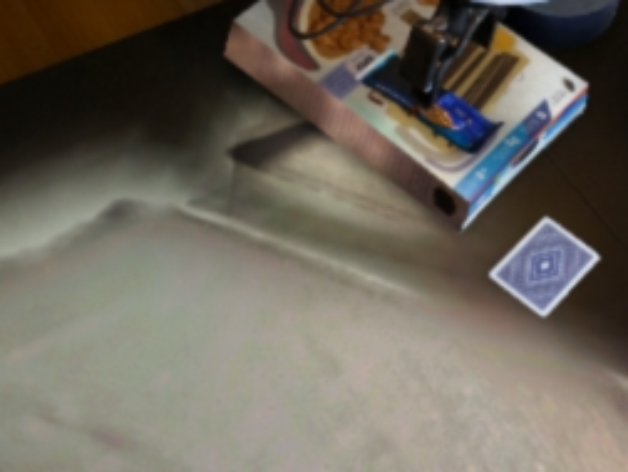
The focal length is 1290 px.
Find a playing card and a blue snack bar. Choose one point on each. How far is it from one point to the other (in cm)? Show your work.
Playing card: at (549, 257), depth ≈ 116.2 cm
Blue snack bar: at (472, 130), depth ≈ 116.1 cm
Difference in the image plane ≈ 13.3 cm
Depth difference = 116.2 − 116.1 = 0.1 cm
Distance = √(difference in the image plane² + depth difference²) = √(13.3² + 0.1²) = 13.3 cm
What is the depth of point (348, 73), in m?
1.18
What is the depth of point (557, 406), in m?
1.08
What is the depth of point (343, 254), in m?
1.14
